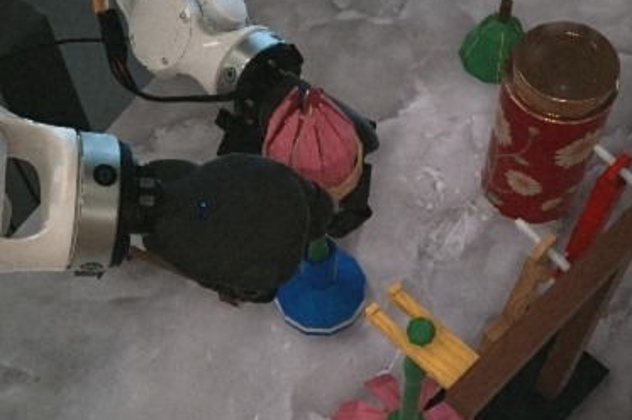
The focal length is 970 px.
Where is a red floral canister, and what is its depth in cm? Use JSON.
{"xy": [517, 178], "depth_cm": 91.8}
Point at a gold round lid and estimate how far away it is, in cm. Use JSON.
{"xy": [544, 53], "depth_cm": 83.6}
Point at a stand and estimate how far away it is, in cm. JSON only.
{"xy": [534, 398], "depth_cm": 88.0}
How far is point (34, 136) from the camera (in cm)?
54.5
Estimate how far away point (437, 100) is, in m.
1.051
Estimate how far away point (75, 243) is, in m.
0.533
